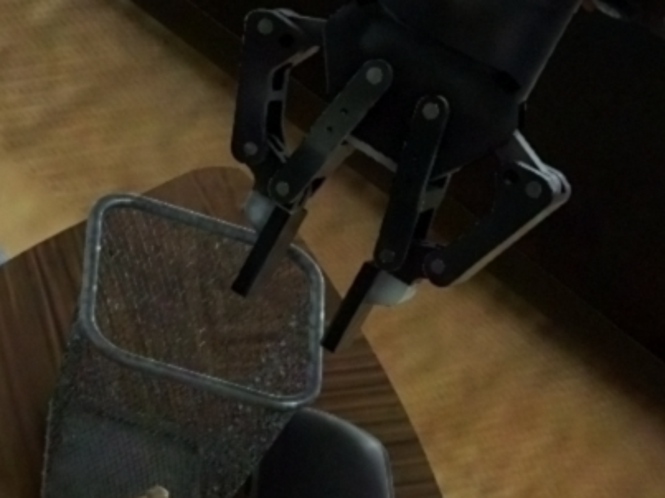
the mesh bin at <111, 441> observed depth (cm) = 158
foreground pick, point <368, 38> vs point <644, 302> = point <368, 38>
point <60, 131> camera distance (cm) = 327
